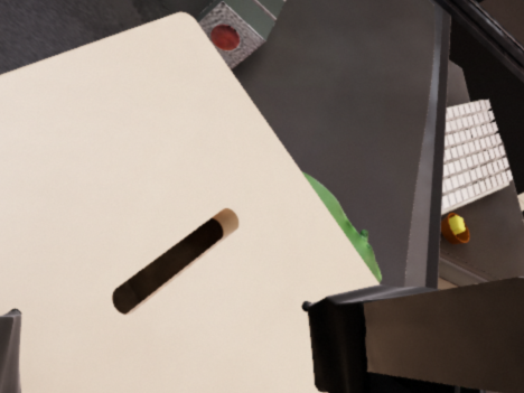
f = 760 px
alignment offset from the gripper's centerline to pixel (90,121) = 0.9 inches to the left, then 1.4 inches up.
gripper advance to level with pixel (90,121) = 3.7 inches.
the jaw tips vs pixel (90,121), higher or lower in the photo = Lower.
